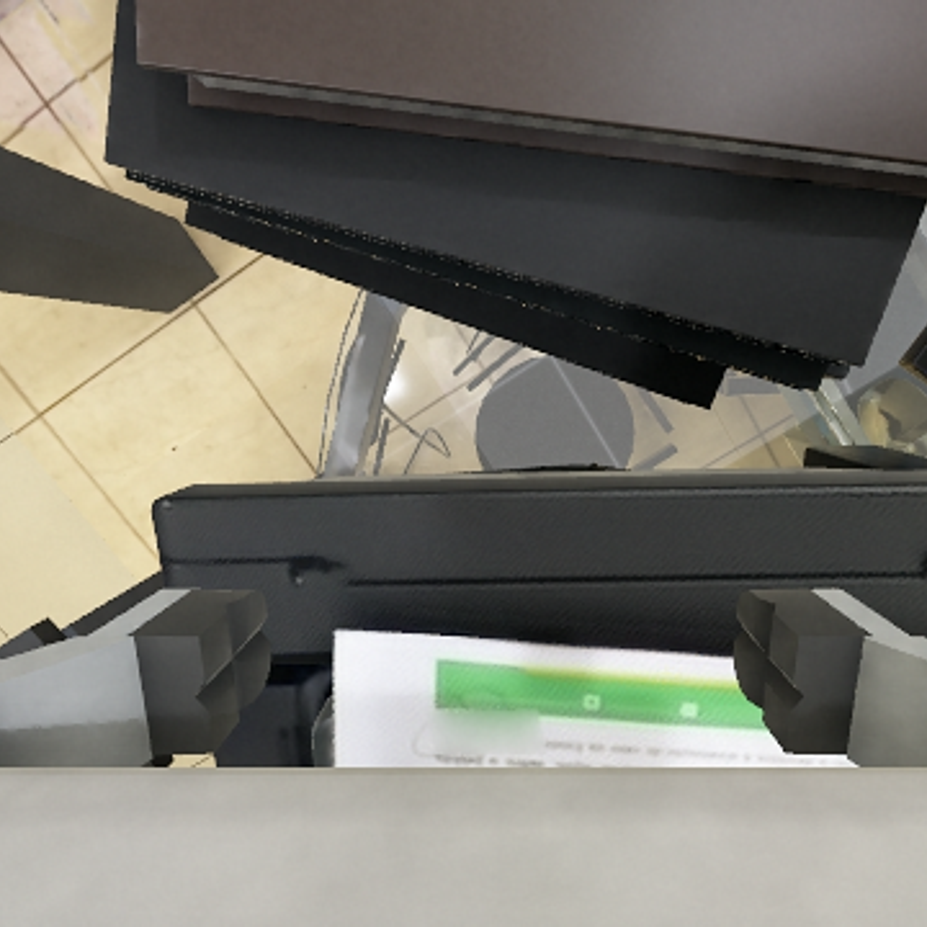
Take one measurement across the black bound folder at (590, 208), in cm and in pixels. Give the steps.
True size ≈ 30.3 cm
Edge pixels: (111, 89), (896, 285)
Size in the image = sqrt((896 - 111)^2 + (285 - 89)^2) = 809 px
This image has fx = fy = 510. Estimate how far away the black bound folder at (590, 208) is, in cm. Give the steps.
Distance from the camera = focal length * true size / size in the image = 510 * 30.3 / 809 = 19.1 cm
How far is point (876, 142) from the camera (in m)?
0.16
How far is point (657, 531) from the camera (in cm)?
15.5
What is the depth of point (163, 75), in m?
0.18
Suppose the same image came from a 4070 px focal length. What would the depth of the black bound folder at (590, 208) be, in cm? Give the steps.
Distance from the camera = focal length * true size / size in the image = 4070 * 30.3 / 809 = 152.4 cm
